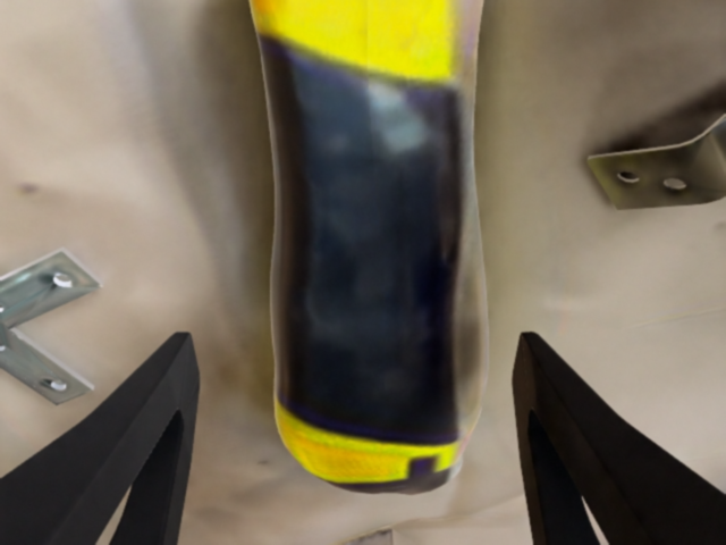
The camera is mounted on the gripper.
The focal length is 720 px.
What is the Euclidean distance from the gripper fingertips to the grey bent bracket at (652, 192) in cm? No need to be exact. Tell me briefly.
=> approx 7 centimetres
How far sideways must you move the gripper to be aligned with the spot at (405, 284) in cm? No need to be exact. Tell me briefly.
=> Probably 1 centimetre right.
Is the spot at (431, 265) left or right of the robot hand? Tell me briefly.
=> I'm going with right.
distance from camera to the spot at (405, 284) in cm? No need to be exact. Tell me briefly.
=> Its depth is about 14 centimetres.
